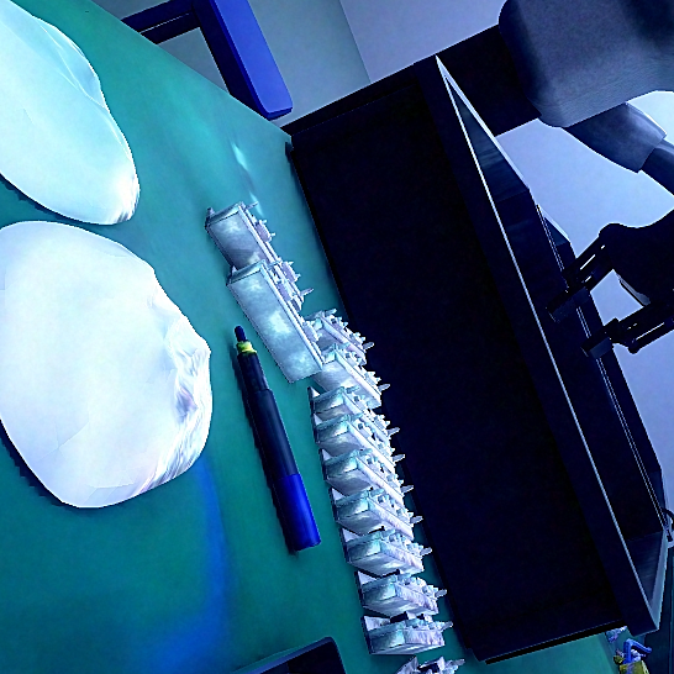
Can you estimate how far the blue stool @ 228,43 is from the black bin @ 493,512 (inches)? Leave out the unit. 56.5
Report the depth value at the blue stool @ 228,43. Measure in inches. Leave out the unit. 80.9
depth from camera for the black bin @ 493,512
Measure in inches. Leave out the unit. 34.0
How much is the distance from the white rounded mound @ 9,78 to the spot at 621,403 (inches)? Leave out the unit. 70.6
Which of these is closer to the viewer: the spot at 325,279 or the white rounded mound @ 9,78? white rounded mound @ 9,78
